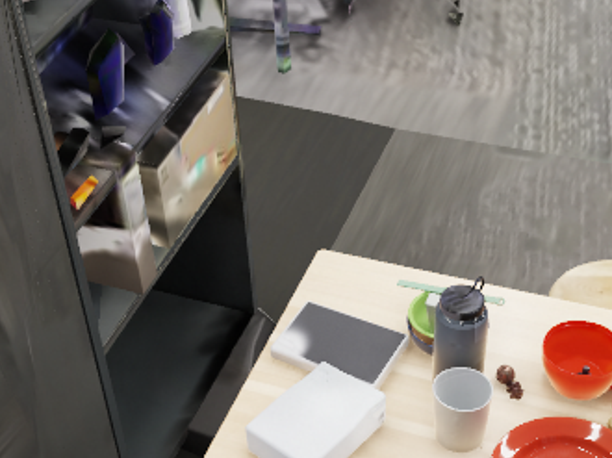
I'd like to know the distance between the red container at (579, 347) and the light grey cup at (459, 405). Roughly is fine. Roughly 0.3 m.
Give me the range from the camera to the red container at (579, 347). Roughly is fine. Around 2.1 m.
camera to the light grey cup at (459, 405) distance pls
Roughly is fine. I'd estimate 2.0 m.
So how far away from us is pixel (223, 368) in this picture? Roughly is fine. Pixel (223, 368) sits about 3.3 m away.
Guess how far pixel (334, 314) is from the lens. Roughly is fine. Looks like 2.2 m.
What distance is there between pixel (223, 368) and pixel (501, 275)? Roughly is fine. About 1.0 m, straight-line.
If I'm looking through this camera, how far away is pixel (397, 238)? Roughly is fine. It's 3.9 m away.
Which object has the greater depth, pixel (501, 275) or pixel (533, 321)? My answer is pixel (501, 275).
